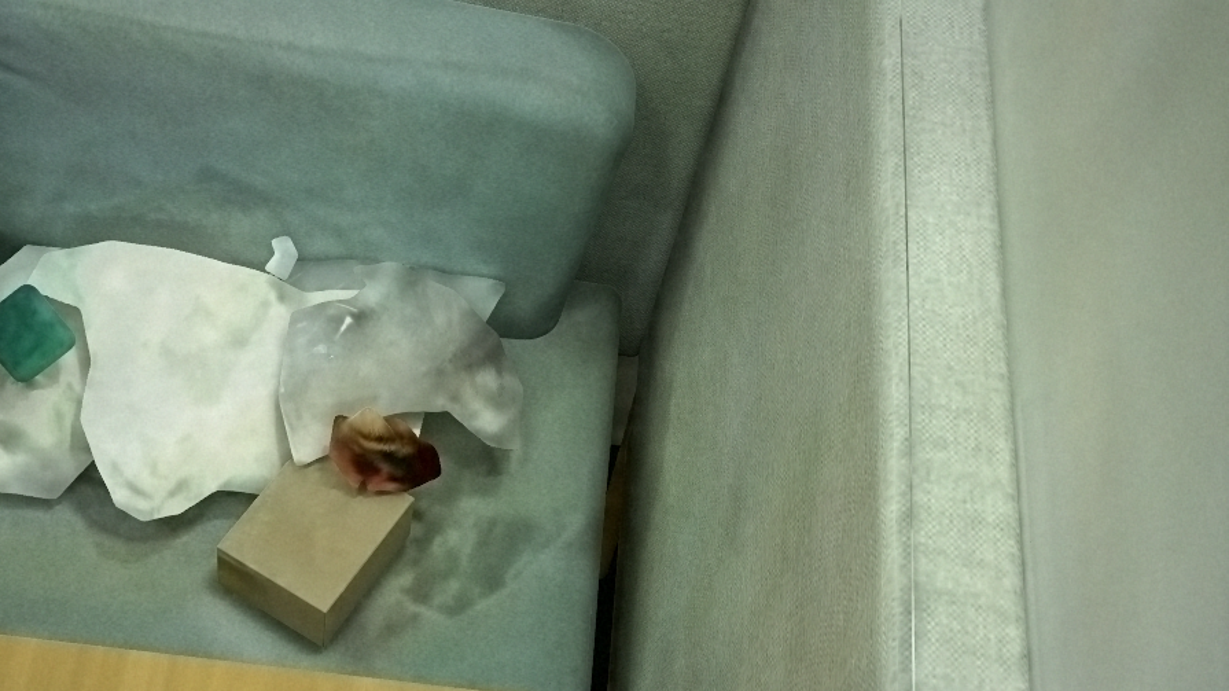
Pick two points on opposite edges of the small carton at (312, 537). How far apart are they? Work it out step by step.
True span ≈ 10.5 cm
Endpoints: (258, 496), (372, 583)
Apparent span = √((372 - 258)² + (583 - 496)²) = 143 px
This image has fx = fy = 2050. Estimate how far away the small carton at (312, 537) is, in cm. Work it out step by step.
Depth = focal length × true span / apparent span = 2050 × 10.5 / 143 = 150.5 cm
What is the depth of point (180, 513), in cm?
148.1
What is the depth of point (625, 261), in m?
1.74
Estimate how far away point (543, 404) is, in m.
1.65
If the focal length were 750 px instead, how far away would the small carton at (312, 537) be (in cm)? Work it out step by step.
Depth = focal length × true span / apparent span = 750 × 10.5 / 143 = 55.1 cm
